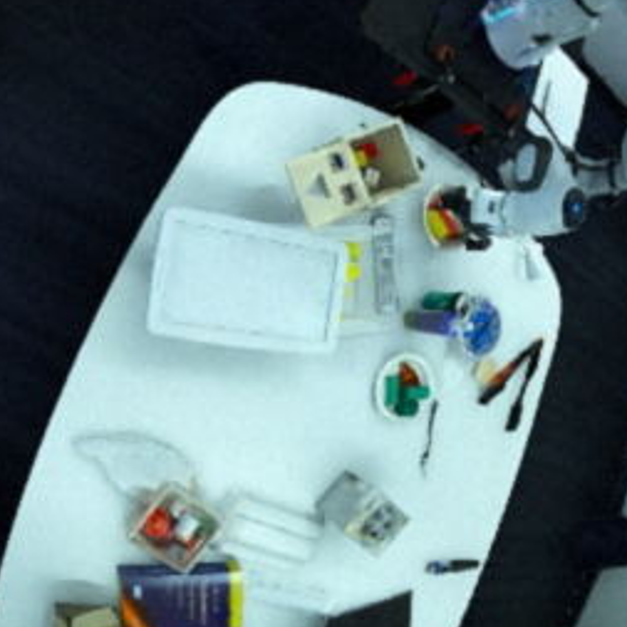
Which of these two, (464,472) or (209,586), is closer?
(209,586)

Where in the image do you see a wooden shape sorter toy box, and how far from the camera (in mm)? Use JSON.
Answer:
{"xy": [395, 177], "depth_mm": 1005}

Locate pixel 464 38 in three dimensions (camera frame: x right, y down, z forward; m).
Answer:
(0.303, -0.563, 0.929)

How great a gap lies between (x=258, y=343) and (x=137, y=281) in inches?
9.52

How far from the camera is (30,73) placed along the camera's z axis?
1.365 meters

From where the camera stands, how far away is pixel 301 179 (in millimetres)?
853

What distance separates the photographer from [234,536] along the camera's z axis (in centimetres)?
96.0

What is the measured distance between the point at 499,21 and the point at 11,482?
185.7cm

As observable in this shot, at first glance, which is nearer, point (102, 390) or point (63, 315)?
point (102, 390)

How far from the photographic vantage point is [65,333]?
1.498m

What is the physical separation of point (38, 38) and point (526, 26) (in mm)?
1455

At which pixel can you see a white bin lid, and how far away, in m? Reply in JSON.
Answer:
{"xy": [214, 293], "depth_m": 0.813}

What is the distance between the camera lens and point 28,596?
0.802 meters

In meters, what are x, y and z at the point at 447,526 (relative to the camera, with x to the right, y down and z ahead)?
(0.320, 0.548, 1.216)

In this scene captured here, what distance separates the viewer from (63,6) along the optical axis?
54.11 inches

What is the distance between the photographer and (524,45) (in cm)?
89.6

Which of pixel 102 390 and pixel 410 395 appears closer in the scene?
pixel 102 390

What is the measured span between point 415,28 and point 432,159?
31.2cm

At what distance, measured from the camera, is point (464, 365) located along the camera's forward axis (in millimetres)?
1204
